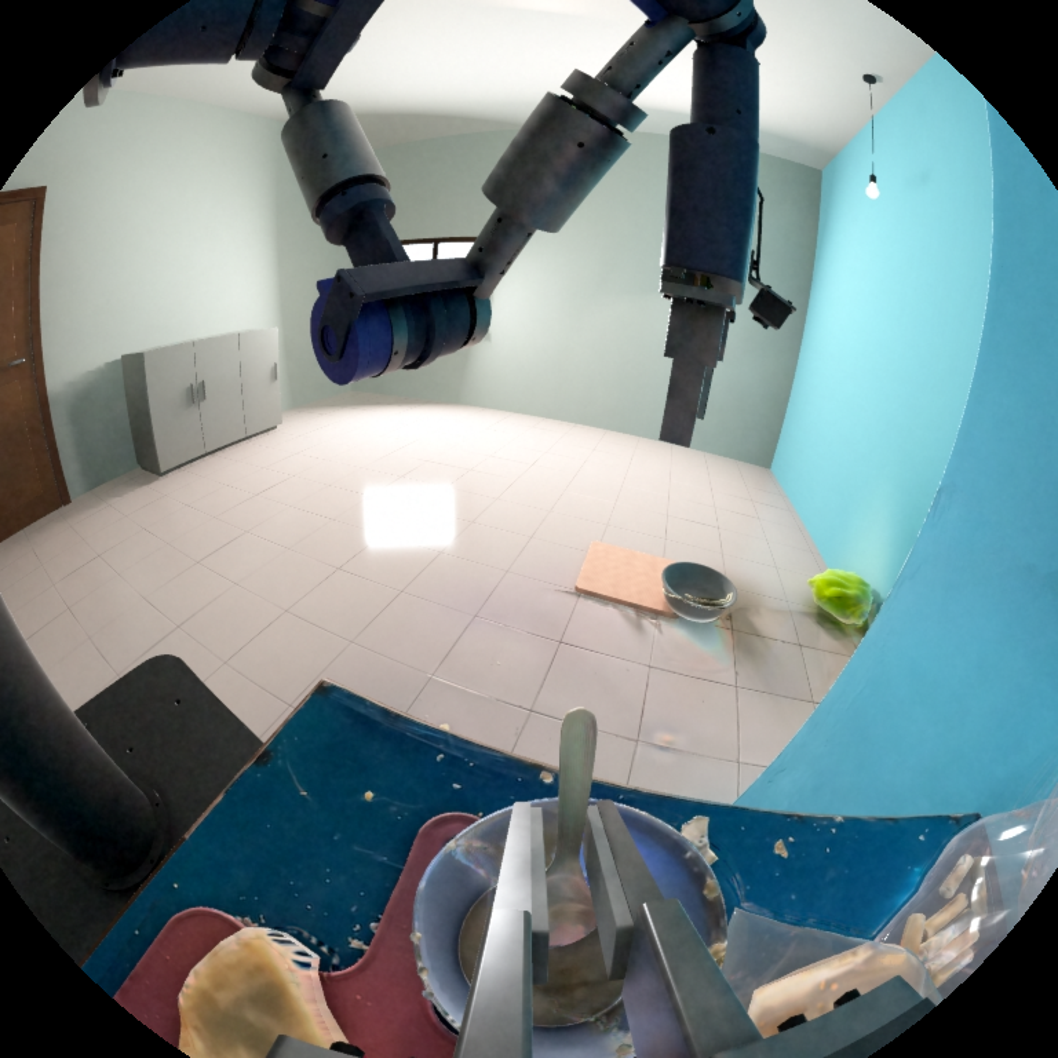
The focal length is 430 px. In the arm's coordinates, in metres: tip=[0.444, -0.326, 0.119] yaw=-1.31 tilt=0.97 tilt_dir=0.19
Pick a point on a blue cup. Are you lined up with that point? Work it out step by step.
Blue cup: at (475, 845)
Spot straight below the gripper: (532, 892)
Error right in the image ≈ -0.023 m
Error up in the image ≈ 0.007 m
Image right, in the arm's axes = (cos(yaw), sin(yaw)) = (cos(-1.31), sin(-1.31)) = (0.258, -0.966)
Image up, in the arm's axes = (-sin(yaw), cos(yaw)) = (0.966, 0.258)
Move = error right * image right + error up * image up = -0.023 * (0.258, -0.966) + 0.007 * (0.966, 0.258) = (0.001, 0.024) m
Target = tip + move = (0.444, -0.326) + (0.001, 0.024) = (0.445, -0.302) m
Length of the move = sqrt(0.001^2 + 0.024^2) = 0.024 m
Lined up (within 0.02 m)? 0.024 >= 0.02, so no
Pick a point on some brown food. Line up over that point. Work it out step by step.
Brown food: at (595, 987)
Spot straight below the gripper: (532, 892)
Error right in the image ≈ 0.024 m
Error up in the image ≈ -0.045 m
Image right, in the arm's axes = (cos(yaw), sin(yaw)) = (cos(-1.31), sin(-1.31)) = (0.258, -0.966)
Image up, in the arm's axes = (-sin(yaw), cos(yaw)) = (0.966, 0.258)
Move = error right * image right + error up * image up = 0.024 * (0.258, -0.966) + (-0.045) * (0.966, 0.258) = (-0.037, -0.035) m
Target = tip + move = (0.444, -0.326) + (-0.037, -0.035) = (0.407, -0.361) m
Length of the move = sqrt((-0.037)^2 + (-0.035)^2) = 0.051 m
Lined up before the move (within 0.02 m)? 0.051 >= 0.02, so no
